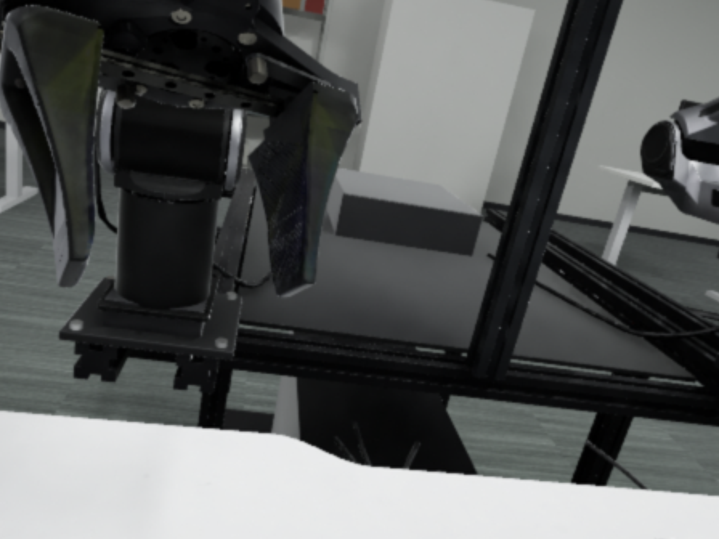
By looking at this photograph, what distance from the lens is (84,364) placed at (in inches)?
16.09

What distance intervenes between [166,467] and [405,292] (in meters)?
0.434

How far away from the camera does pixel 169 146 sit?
378mm

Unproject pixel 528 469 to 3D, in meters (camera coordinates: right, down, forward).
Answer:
(0.495, 0.588, 1.726)

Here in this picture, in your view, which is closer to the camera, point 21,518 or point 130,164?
point 21,518

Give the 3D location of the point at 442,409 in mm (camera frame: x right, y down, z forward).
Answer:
(135, 231, 957)

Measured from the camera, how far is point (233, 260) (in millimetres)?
633

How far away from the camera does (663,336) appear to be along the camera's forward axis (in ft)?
2.269

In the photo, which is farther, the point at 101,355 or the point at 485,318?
the point at 485,318

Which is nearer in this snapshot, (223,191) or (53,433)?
(53,433)

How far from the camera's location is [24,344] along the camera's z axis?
1792mm

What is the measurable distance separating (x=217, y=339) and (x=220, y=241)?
0.287 metres

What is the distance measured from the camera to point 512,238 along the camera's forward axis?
510 mm

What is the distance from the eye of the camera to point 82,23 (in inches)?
6.30

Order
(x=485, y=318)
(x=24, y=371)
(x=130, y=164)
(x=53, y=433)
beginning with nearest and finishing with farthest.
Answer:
(x=53, y=433)
(x=130, y=164)
(x=485, y=318)
(x=24, y=371)

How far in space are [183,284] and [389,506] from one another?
0.683ft

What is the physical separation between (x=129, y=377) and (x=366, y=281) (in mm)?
1276

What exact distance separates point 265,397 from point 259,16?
1.688 m

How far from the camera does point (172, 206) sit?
0.388 metres

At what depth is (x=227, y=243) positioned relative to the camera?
2.314 feet

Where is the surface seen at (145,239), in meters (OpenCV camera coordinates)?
(-0.150, -0.021, 0.395)

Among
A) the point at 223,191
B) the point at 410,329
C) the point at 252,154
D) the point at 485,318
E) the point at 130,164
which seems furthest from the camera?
the point at 223,191

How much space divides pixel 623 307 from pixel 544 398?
276 mm
